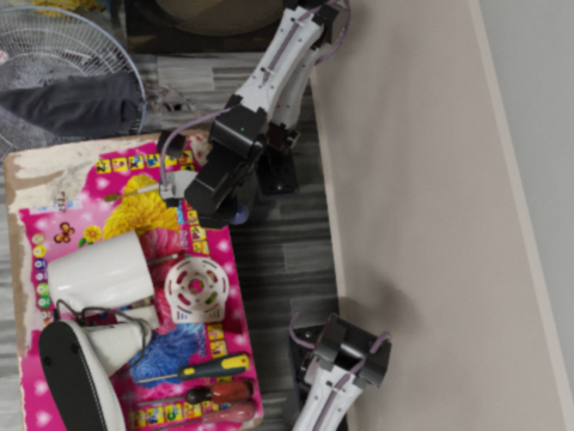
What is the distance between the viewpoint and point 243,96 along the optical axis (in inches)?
47.92

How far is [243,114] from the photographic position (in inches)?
47.75

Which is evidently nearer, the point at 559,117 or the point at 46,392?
the point at 559,117

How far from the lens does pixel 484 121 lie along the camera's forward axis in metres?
1.038

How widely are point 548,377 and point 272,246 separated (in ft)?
3.419

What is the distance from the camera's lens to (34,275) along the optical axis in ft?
4.758

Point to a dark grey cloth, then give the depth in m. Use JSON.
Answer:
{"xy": [47, 107], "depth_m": 1.815}

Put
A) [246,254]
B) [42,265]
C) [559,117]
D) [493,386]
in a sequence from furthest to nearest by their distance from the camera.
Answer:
[246,254], [42,265], [493,386], [559,117]

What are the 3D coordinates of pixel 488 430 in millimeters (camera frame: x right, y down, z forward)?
(263, 280, 1042)

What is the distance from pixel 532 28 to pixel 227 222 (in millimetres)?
637

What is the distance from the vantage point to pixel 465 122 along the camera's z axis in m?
1.101

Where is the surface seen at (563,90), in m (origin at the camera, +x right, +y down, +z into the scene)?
(0.300, -0.136, 0.866)

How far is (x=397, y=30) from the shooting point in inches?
54.94

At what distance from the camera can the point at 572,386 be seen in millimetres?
864

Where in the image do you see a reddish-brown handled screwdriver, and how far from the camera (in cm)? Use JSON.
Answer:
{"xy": [196, 396], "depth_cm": 137.2}

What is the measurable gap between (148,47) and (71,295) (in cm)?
86.9

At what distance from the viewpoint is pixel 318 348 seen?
0.989 m

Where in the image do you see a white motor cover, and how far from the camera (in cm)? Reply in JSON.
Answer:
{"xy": [202, 273], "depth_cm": 148.9}

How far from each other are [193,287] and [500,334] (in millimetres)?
653

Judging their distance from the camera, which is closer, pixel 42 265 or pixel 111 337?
pixel 111 337
